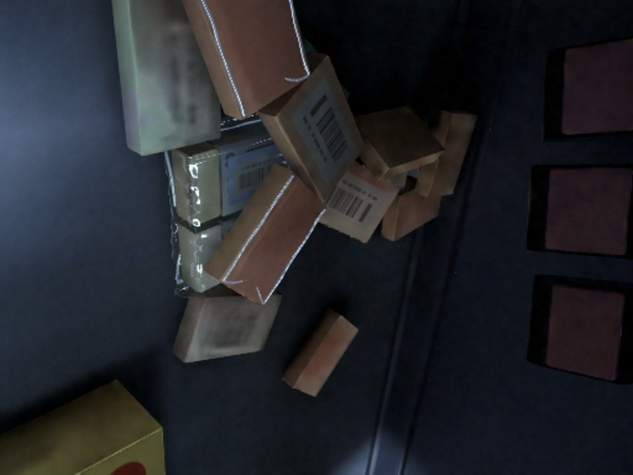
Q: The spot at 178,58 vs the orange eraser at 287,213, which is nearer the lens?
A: spot at 178,58
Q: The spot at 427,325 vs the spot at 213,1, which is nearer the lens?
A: spot at 213,1
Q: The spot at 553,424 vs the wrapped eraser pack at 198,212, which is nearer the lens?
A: wrapped eraser pack at 198,212
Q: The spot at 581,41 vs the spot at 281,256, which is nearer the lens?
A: spot at 281,256
